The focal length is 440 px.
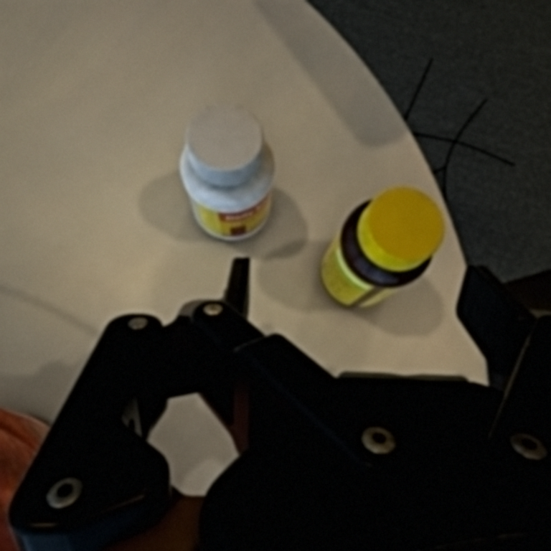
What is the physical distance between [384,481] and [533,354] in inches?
2.01

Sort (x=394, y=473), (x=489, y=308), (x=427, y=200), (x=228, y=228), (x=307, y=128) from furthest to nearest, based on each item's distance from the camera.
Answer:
(x=307, y=128) → (x=228, y=228) → (x=427, y=200) → (x=489, y=308) → (x=394, y=473)

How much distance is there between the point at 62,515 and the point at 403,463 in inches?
2.06

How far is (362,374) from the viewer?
10.0 cm

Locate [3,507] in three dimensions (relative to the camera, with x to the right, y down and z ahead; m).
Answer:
(-0.133, 0.113, 0.214)

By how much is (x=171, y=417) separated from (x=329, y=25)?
0.325 meters

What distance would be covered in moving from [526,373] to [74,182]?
30.9cm

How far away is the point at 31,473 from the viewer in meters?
0.070

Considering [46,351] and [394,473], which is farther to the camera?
[46,351]

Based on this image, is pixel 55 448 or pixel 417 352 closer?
pixel 55 448

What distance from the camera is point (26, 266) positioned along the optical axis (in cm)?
29.9

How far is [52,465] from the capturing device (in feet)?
0.236

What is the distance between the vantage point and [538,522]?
2.70 inches

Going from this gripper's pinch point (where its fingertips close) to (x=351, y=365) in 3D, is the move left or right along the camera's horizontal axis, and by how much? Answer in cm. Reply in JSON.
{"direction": "right", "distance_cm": 2.2}

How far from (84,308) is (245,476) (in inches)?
9.98

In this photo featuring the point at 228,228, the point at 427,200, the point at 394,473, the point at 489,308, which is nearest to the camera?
the point at 394,473

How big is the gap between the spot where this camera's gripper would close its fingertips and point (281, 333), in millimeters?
136

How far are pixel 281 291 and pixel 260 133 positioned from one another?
11.7cm

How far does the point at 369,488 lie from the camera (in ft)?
0.231

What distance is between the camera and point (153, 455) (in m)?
0.075

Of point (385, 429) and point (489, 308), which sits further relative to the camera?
point (489, 308)

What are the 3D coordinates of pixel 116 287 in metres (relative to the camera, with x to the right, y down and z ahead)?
(-0.109, 0.008, 0.299)

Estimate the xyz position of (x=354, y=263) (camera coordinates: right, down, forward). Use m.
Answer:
(0.041, -0.006, 0.226)

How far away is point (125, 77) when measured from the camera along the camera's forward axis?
13.20 inches

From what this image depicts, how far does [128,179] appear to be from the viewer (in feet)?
1.040

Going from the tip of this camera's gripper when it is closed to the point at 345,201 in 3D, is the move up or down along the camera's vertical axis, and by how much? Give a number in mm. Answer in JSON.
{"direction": "up", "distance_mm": 53}

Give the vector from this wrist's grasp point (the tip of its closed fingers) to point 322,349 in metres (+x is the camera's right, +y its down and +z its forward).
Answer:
(0.002, 0.052, 0.126)
